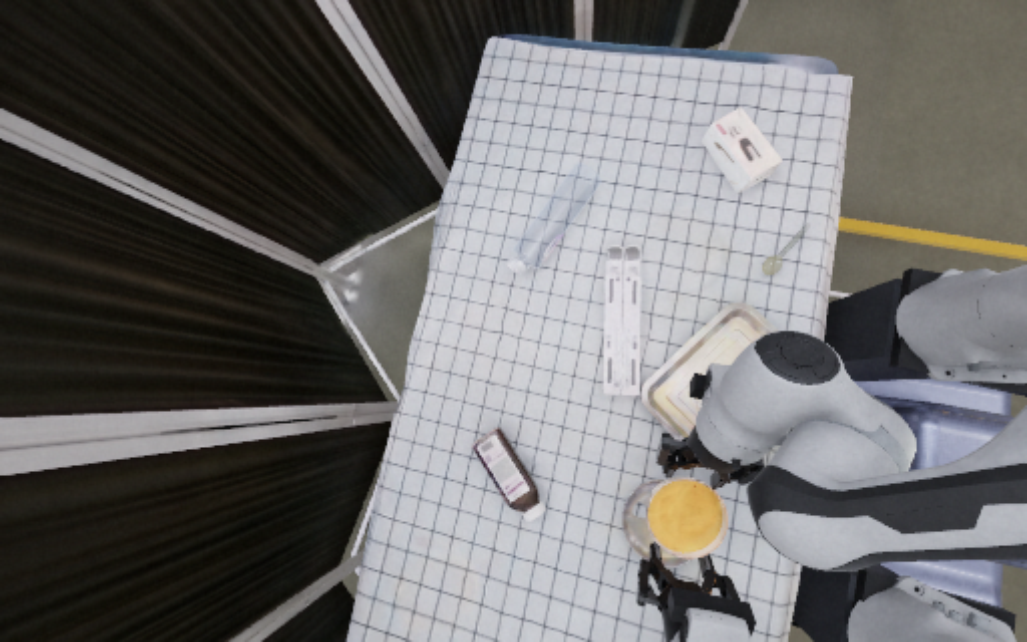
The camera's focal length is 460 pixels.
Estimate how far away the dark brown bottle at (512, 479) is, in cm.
76.7
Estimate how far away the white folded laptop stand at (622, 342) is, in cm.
84.9
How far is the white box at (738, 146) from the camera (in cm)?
82.5
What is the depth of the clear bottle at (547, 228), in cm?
84.0
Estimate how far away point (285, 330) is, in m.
1.145
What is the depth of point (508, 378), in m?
0.861
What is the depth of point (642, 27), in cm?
130.5
